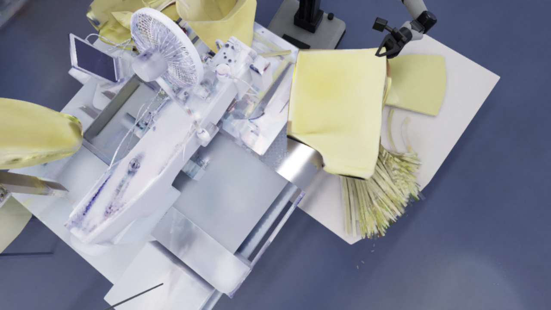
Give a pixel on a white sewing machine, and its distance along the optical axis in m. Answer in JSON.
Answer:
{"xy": [132, 182], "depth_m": 0.809}

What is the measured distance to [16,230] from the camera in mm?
1445

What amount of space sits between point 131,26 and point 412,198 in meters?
1.21

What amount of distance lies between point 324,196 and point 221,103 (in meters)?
0.71

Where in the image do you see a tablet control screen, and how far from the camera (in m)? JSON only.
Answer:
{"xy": [86, 62], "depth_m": 1.136}

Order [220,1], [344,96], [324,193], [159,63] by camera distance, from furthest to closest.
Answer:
1. [324,193]
2. [220,1]
3. [344,96]
4. [159,63]

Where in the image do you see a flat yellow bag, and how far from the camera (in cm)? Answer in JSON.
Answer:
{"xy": [349, 96], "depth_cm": 99.2}

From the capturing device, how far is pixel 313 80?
1033mm

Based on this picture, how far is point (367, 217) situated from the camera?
1.27 meters

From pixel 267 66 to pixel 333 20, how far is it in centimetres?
132.9

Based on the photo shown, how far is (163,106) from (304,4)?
3.888ft

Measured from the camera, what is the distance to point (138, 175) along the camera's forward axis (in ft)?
2.68

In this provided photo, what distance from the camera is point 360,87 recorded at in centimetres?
99.2

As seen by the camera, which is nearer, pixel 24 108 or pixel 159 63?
pixel 159 63

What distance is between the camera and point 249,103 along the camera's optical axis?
3.735 feet

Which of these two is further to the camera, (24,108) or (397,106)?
(397,106)

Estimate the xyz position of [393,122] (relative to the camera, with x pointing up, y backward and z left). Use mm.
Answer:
(158, -1447, -582)

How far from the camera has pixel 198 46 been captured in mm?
1198

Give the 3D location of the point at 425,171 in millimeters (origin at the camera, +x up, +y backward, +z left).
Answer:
(-76, -1392, -708)

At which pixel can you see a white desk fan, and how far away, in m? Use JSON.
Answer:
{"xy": [160, 60], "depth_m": 0.659}

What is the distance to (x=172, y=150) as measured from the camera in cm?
83.7
